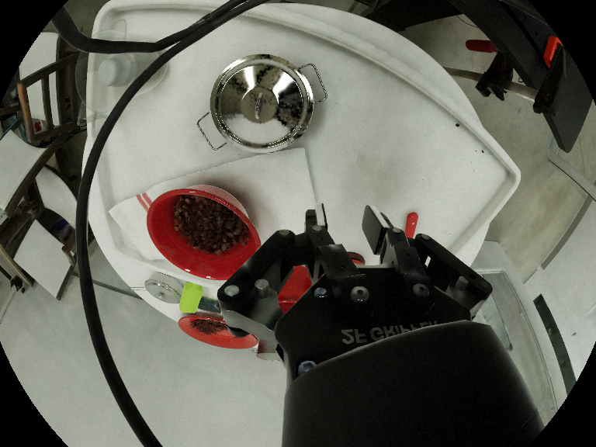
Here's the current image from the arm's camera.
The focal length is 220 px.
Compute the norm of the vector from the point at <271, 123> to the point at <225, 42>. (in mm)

~110 millimetres

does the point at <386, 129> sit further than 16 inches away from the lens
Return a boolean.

false

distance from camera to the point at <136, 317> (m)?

The depth is 0.789 metres.

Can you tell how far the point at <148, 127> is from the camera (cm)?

The camera is 22.1 centimetres from the point at <148, 127>.

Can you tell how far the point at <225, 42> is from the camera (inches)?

I'd say 6.5 inches.

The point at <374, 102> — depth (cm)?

20.9 centimetres from the camera.

